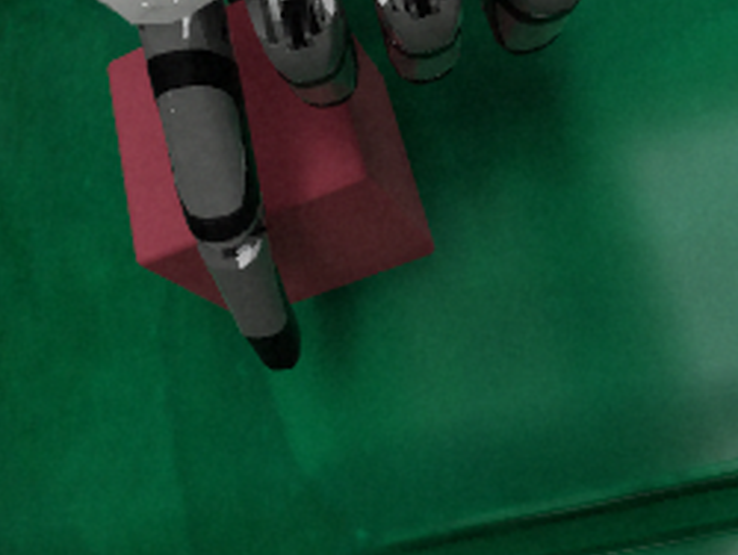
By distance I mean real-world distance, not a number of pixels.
From the spot at pixel 16,193 to the spot at pixel 515,376 it is 7.2in.
Subtracting the depth of the spot at pixel 715,208 from that of the spot at pixel 16,193 gives 3.0in.
The direct distance between the spot at pixel 361,447 and the spot at pixel 715,208 works out to 4.2in.
Looking through the camera, the spot at pixel 373,476 is about 9.2in away.
